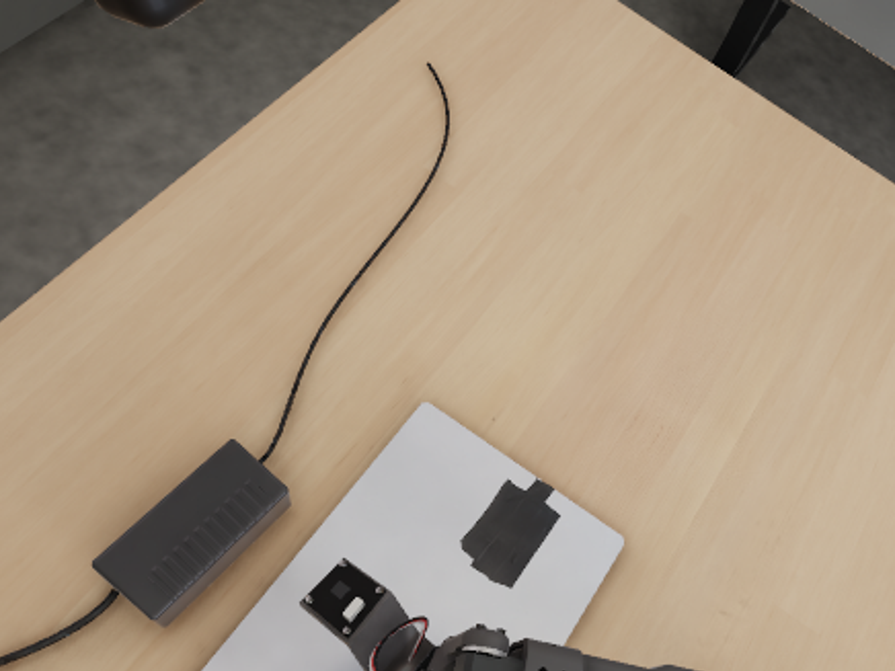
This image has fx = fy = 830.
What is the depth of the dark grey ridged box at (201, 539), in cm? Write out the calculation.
Actual size ≈ 6.4 cm
Edges: (162, 499), (227, 566)
Apparent size = √((227 − 162)² + (566 − 499)²) = 93 px
Distance = focal length × actual size ÷ apparent size = 830 × 6.4 ÷ 93 = 57.1 cm
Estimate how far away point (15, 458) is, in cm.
59.8
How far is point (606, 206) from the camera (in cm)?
81.9
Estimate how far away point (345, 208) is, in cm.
74.9
